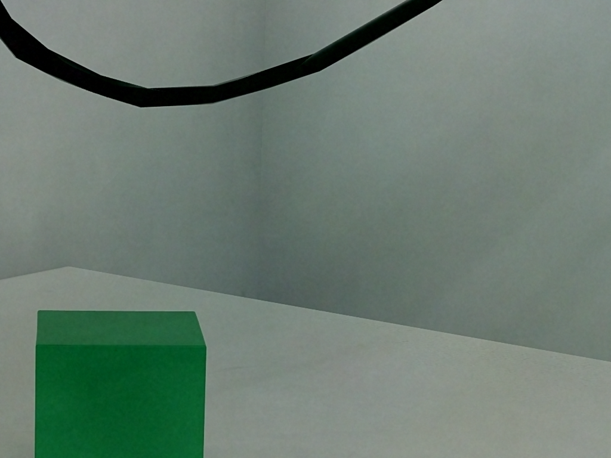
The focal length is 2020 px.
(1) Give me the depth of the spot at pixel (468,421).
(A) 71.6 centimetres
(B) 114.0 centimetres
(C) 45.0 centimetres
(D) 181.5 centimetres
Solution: A
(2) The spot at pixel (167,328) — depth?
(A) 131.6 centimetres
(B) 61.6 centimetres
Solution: B
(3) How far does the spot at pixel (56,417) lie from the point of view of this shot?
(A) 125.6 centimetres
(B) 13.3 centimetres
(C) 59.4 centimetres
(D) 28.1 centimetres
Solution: C
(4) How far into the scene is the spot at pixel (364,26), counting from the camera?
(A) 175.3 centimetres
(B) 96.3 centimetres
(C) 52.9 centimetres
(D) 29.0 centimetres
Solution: C
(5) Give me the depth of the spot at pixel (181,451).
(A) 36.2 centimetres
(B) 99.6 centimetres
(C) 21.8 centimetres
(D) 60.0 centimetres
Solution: D
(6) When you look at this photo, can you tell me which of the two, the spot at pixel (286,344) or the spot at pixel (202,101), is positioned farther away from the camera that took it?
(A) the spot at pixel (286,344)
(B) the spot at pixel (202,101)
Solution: A
